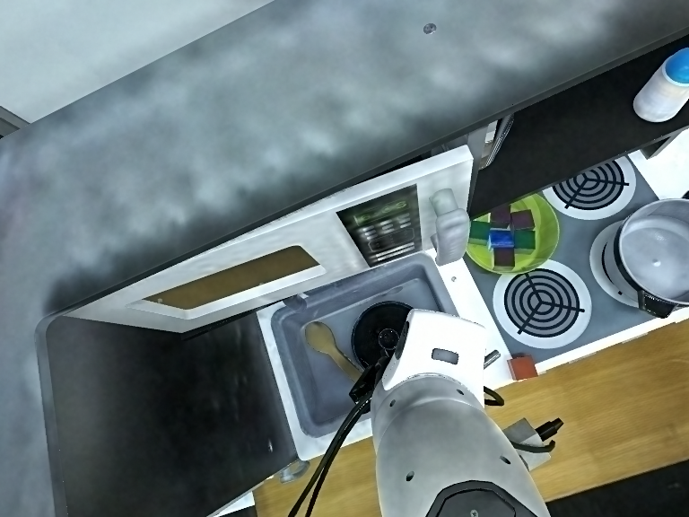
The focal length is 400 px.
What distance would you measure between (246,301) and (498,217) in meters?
0.35

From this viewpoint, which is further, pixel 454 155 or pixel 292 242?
pixel 292 242

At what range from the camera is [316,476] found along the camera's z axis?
1.121 ft

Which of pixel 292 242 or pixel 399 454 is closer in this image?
pixel 399 454

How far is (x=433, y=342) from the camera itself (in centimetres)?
31.6

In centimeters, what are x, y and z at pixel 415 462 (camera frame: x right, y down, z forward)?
(3.7, 10.5, 20.6)

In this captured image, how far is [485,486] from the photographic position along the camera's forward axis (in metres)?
0.18

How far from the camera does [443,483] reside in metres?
0.19

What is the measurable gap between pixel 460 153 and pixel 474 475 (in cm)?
16.3

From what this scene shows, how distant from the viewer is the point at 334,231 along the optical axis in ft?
0.85

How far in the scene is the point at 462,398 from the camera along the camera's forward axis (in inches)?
10.89

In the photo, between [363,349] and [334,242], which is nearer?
[334,242]

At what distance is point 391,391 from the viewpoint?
0.995 feet

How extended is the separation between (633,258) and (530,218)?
13.6 cm

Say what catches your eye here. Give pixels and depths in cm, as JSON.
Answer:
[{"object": "green block", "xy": [480, 232], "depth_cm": 53.2}, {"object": "orange cube", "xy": [515, 365], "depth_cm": 48.4}, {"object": "purple block", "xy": [518, 220], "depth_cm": 52.5}, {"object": "spoon", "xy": [320, 340], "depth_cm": 63.4}, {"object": "white bottle", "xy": [674, 84], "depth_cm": 30.5}]

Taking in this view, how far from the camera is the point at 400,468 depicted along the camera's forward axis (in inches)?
8.30

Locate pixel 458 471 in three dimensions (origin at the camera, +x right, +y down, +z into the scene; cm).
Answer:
(5.4, 10.1, 19.0)

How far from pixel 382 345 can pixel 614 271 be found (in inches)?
12.21
